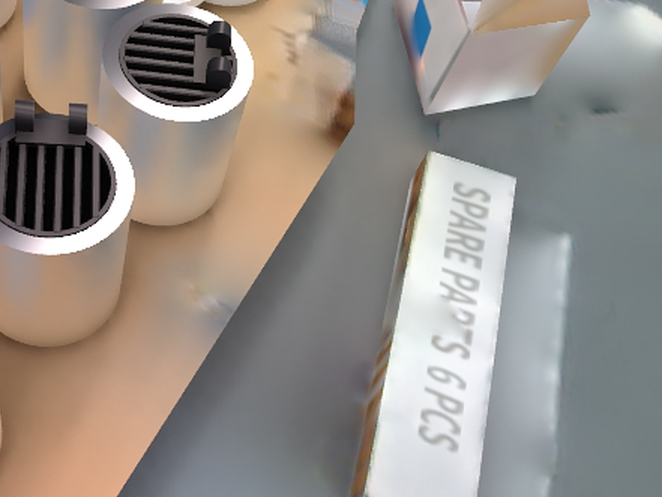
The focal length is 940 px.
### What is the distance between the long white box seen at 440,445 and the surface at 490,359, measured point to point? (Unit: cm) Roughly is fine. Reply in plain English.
The real-world distance between the long white box seen at 440,445 and the surface at 490,359 is approximately 7cm.

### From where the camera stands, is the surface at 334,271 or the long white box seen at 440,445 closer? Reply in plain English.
In the depth comparison of the surface at 334,271 and the long white box seen at 440,445, the closer one is the long white box seen at 440,445.

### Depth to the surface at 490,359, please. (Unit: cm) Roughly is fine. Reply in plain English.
Seen from the camera, the surface at 490,359 lies at a depth of 63cm.

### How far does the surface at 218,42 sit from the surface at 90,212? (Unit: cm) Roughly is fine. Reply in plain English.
The segment joining the surface at 90,212 and the surface at 218,42 has a length of 13cm.

